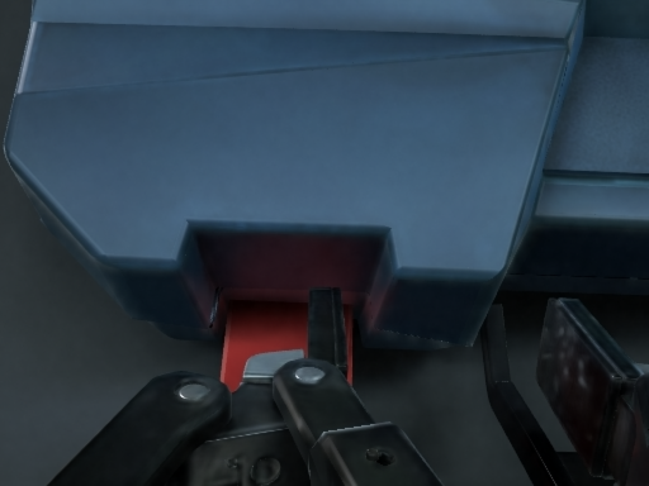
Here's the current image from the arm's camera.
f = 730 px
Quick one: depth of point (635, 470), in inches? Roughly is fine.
~4 inches
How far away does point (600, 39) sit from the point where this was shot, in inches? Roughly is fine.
~7 inches
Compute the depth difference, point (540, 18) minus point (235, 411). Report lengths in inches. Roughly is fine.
~2 inches
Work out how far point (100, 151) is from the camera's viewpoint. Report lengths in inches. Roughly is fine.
~6 inches
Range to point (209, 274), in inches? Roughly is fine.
~7 inches
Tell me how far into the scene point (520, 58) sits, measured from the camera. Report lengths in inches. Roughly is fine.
~7 inches
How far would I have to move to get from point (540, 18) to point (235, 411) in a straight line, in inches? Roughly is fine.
~5 inches
